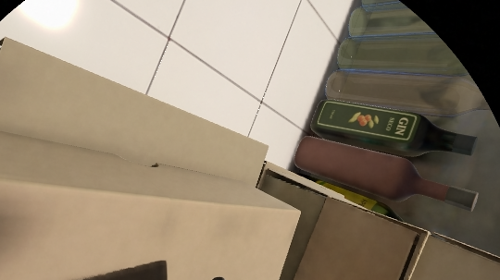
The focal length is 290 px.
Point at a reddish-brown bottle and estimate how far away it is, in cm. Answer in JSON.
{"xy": [397, 176], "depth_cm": 44.5}
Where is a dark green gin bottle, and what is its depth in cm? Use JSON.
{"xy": [356, 122], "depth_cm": 52.1}
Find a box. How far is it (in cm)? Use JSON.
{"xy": [108, 116], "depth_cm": 17.8}
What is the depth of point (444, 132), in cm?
44.5
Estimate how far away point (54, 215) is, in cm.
10.4
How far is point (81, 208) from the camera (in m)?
0.109
